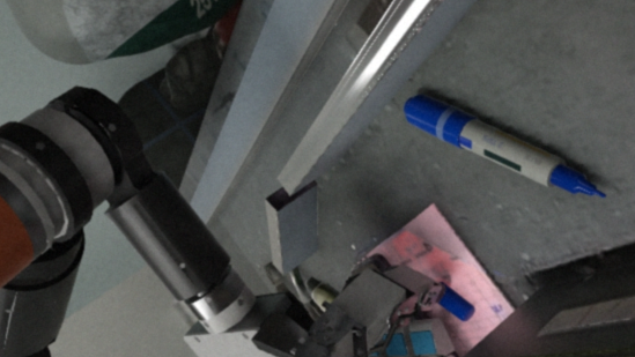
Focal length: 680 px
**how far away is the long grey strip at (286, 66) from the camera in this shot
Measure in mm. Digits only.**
516

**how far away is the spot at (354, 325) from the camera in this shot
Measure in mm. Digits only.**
421

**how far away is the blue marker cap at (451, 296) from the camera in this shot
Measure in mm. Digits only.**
528

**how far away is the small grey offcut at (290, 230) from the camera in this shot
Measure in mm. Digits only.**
667

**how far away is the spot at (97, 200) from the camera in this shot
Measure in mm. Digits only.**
411

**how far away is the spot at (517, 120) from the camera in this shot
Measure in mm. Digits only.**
374

